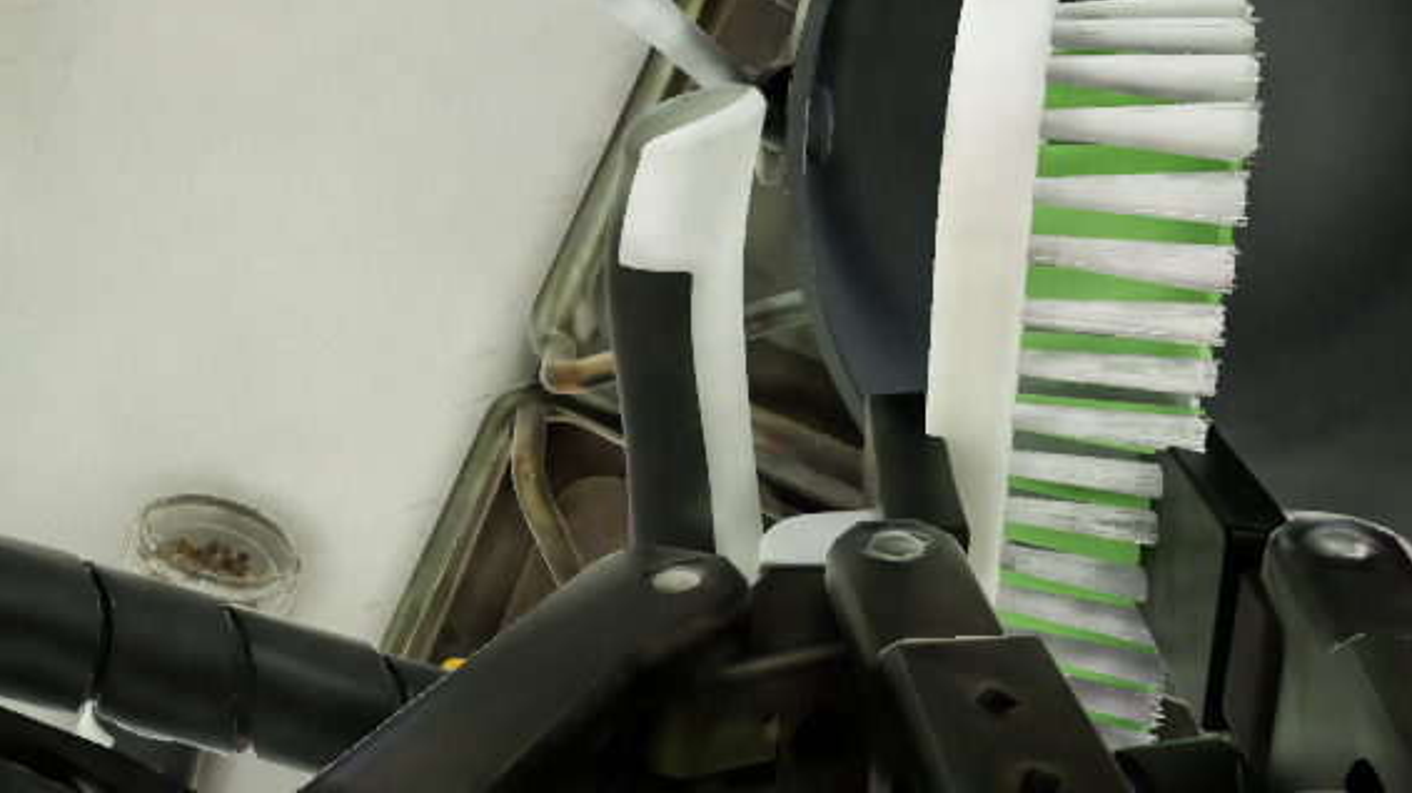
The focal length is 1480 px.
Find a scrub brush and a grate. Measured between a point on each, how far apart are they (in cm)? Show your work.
Scrub brush: at (1073, 248), depth ≈ 14.4 cm
Grate: at (597, 372), depth ≈ 32.1 cm
Gap in the image plane ≈ 7.2 cm
Depth gap = 32.1 - 14.4 = 17.7 cm
Distance = √(gap in the image plane² + depth gap²) = √(7.2² + 17.7²) = 19.1 cm
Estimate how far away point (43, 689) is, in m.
0.117
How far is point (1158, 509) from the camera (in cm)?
15.5
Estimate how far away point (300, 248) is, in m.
0.347
